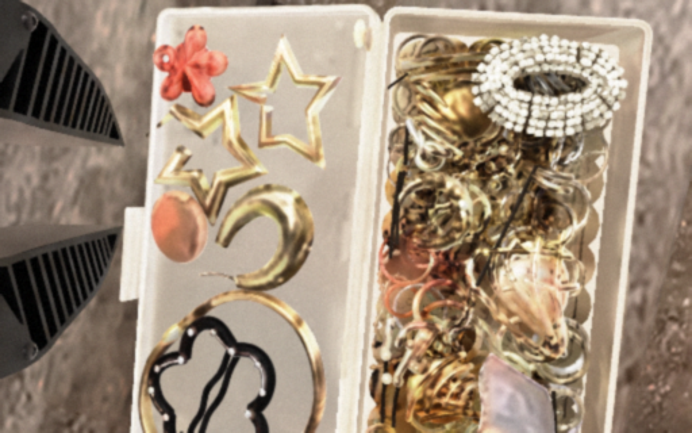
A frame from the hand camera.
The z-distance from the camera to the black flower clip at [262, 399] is 0.208m.
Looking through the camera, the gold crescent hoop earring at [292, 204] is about 0.201m away.
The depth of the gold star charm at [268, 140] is 0.205m.
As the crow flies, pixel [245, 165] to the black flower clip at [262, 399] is 0.069m.
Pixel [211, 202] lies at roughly 0.213m from the camera.
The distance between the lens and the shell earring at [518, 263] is 0.206m.
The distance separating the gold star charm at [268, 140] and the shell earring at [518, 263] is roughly 0.082m.
